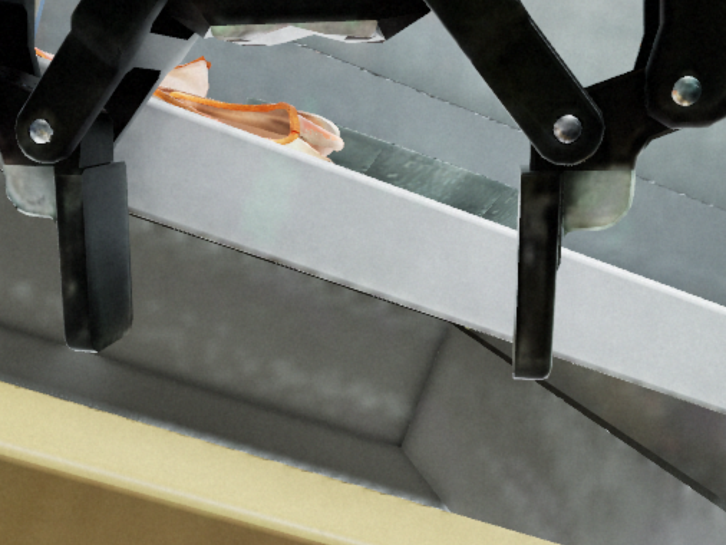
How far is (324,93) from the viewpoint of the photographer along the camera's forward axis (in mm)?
876

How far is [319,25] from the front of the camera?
0.558 feet

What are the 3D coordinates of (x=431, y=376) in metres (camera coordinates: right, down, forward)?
(0.045, 0.071, 0.646)

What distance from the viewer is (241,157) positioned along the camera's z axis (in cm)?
24.1

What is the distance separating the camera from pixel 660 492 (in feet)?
1.259

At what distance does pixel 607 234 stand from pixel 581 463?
0.554 m

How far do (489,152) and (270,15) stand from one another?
76.6 cm

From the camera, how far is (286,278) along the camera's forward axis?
61.6cm

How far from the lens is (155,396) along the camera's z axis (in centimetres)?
55.5

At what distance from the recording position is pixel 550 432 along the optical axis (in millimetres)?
477

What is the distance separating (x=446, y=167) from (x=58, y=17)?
393 mm

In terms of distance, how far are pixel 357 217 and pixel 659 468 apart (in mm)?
207

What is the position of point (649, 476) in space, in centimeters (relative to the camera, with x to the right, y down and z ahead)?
(11.6, 8.4, 39.4)

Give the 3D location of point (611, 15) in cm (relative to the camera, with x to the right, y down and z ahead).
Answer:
(23.5, -24.4, 93.9)

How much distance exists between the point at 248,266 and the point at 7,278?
152 millimetres

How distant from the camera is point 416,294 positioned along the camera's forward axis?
25.8 cm

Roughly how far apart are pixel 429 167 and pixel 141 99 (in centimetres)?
45.5

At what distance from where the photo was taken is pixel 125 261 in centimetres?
20.2
